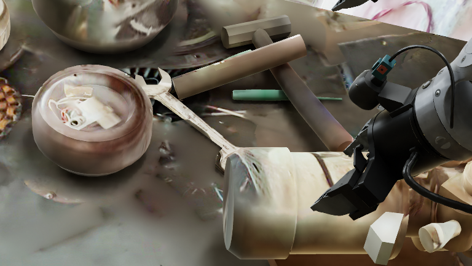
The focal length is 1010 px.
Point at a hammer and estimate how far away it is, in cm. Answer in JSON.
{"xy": [325, 128], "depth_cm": 137.1}
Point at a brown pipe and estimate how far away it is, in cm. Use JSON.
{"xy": [236, 64], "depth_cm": 144.4}
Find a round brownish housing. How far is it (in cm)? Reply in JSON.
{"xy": [85, 128], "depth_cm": 131.2}
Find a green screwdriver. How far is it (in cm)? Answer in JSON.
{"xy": [265, 93], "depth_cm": 146.4}
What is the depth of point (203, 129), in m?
1.409
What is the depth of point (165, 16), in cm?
149.0
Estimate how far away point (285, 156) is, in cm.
116.7
